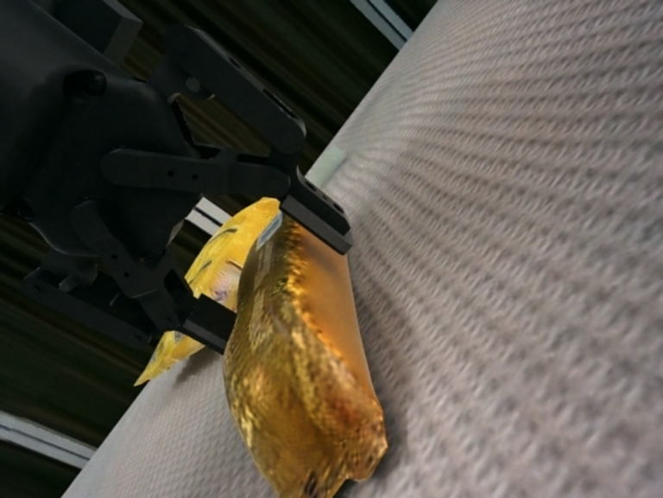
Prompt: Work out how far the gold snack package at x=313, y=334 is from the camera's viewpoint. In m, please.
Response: 0.127

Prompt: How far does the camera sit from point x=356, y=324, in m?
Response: 0.162

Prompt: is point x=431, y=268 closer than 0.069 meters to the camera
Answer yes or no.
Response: no

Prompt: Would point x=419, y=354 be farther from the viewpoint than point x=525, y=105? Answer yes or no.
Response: no

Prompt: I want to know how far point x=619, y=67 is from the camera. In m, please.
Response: 0.137

